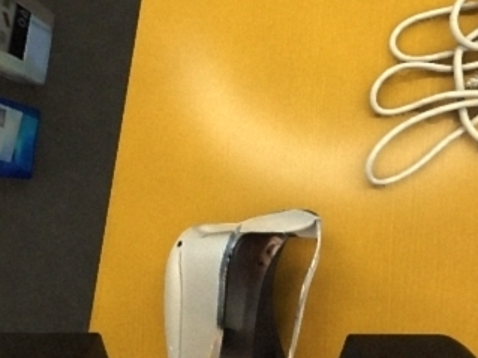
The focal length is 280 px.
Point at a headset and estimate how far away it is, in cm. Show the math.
Location: (204, 318)
Opposite edges: (165, 301), (305, 301)
Span in pixels = 305 − 165 = 140 px
True span ≈ 12.4 cm
Distance = focal length × true span / span in pixels = 280 × 12.4 / 140 = 24.8 cm
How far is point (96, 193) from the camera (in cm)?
158.7
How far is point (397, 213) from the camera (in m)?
0.294
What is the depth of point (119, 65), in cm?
157.2
